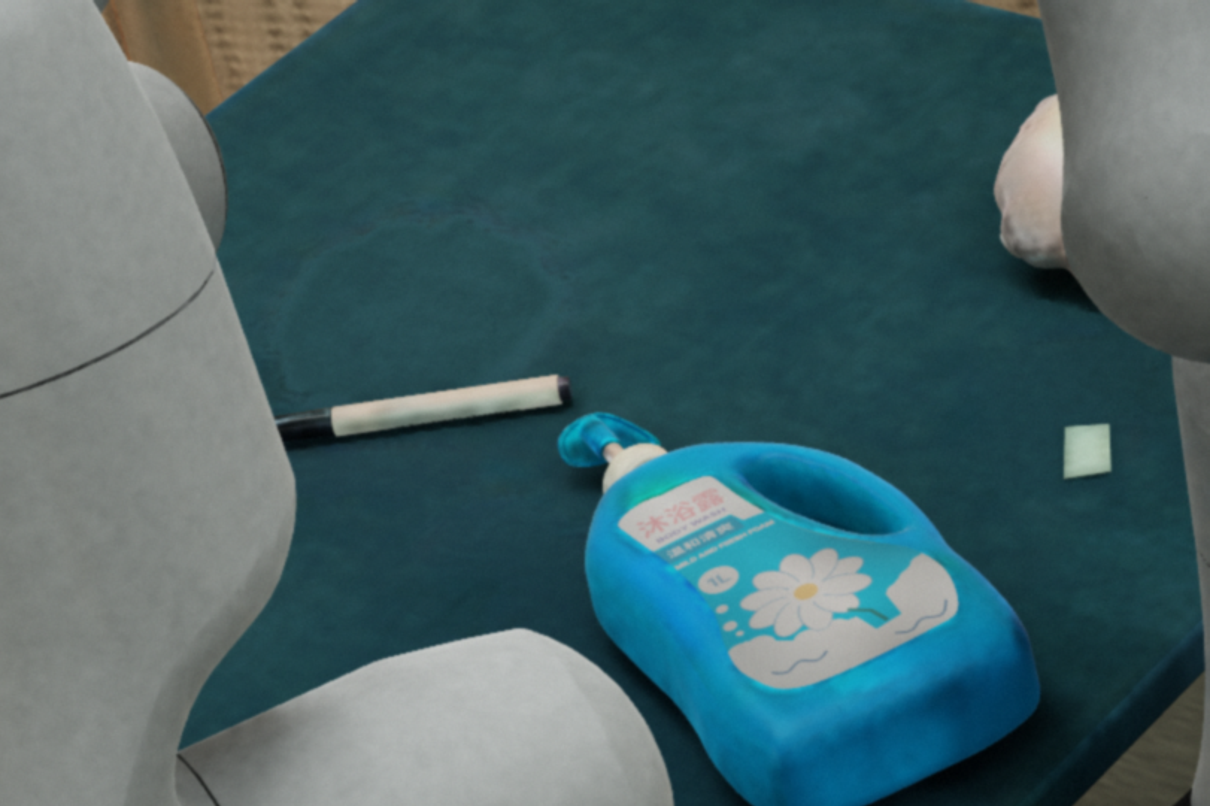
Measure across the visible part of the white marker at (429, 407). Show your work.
Physical span ≈ 11.5 cm
Edge pixels: (331, 422), (571, 387)
Span in the image = √((571 − 331)² + (422 − 387)²) = 243 px
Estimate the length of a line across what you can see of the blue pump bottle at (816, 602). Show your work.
Physical span ≈ 13.6 cm
Edge pixels: (683, 712), (924, 515)
Span in the image = √((924 − 683)² + (712 − 515)²) = 311 px
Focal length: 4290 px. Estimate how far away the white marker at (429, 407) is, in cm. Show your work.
Depth = focal length × physical span ÷ span in the image = 4290 × 11.5 ÷ 243 = 203.0 cm
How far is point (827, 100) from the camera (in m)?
2.182
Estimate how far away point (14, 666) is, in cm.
113.3
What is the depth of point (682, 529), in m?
1.820
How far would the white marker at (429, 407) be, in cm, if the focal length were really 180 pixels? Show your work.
Depth = focal length × physical span ÷ span in the image = 180 × 11.5 ÷ 243 = 8.5 cm
